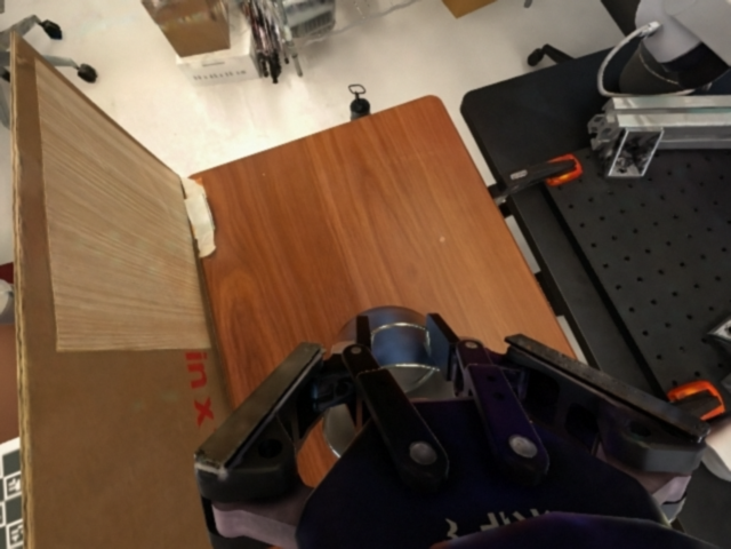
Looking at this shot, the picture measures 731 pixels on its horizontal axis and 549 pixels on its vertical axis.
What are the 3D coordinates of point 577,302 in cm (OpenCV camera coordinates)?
(23.5, 3.1, 31.4)

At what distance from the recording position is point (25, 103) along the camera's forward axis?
18.6cm

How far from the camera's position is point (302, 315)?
0.306 metres

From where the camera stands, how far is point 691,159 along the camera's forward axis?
337mm

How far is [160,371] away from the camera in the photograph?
22.4 centimetres

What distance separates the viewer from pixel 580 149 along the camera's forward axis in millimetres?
361

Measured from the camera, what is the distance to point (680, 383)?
27.9 centimetres

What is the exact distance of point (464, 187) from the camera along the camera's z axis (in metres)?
0.333

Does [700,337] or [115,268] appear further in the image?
[700,337]

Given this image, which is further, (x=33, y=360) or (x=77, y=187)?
(x=77, y=187)

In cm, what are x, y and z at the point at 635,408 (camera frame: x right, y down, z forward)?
(8.1, 4.0, 8.5)

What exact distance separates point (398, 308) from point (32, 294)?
0.211m

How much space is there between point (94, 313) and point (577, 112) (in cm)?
54.9

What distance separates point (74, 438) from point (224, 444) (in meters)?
0.147

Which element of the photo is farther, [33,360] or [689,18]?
[689,18]

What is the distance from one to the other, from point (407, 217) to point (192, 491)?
0.312 m

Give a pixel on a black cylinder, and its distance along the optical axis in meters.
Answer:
(355,108), 0.990 meters

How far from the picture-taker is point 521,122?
0.374 meters
